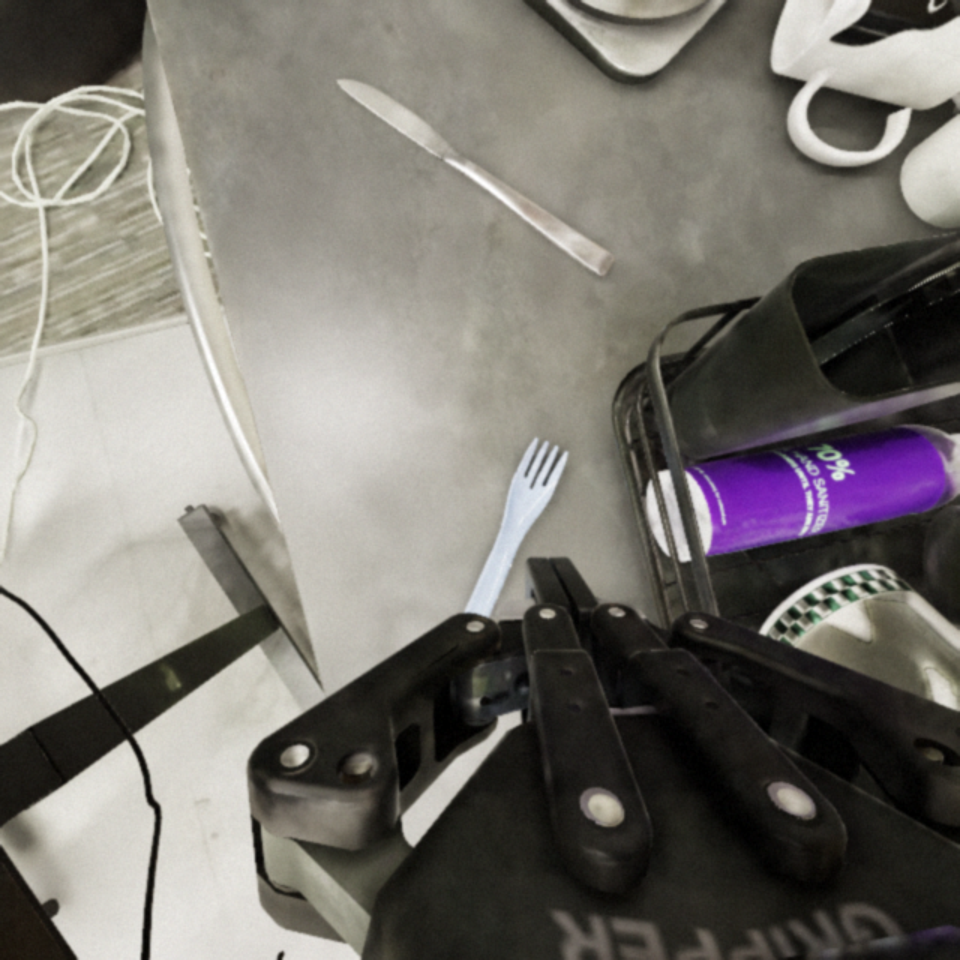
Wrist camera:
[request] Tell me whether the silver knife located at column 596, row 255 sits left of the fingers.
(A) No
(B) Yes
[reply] A
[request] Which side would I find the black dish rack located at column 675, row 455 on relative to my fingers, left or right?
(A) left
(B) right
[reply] B
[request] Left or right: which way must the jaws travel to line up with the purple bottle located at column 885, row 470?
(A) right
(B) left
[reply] A
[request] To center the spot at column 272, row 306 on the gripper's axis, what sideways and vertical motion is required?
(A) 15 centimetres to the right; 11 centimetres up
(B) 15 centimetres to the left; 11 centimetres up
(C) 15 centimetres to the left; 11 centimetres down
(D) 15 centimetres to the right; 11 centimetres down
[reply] B
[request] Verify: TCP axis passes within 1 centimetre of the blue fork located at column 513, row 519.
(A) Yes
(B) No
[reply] B
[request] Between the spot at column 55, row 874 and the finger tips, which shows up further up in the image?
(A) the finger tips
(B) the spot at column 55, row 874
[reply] A
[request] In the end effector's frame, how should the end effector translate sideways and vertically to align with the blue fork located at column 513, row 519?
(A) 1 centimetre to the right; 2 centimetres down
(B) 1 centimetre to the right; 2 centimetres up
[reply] A
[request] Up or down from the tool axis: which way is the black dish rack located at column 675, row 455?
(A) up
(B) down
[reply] A
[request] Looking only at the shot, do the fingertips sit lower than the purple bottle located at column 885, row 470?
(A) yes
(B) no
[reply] A
